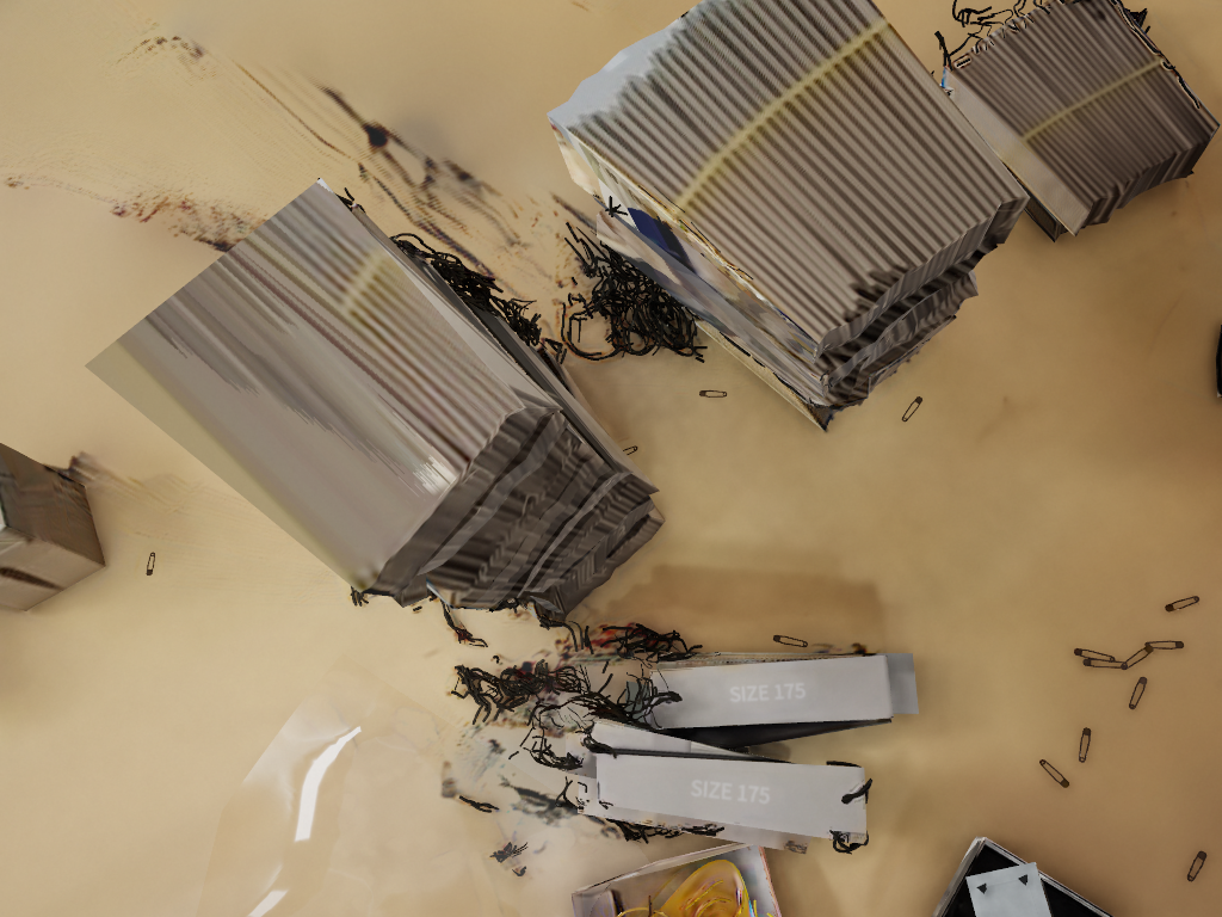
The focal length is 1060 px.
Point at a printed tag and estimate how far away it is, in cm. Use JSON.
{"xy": [683, 786], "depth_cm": 53.4}
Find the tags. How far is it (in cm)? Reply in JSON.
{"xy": [615, 714], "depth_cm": 56.3}
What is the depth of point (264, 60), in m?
0.808
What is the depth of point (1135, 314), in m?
0.645
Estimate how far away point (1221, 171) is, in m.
0.661
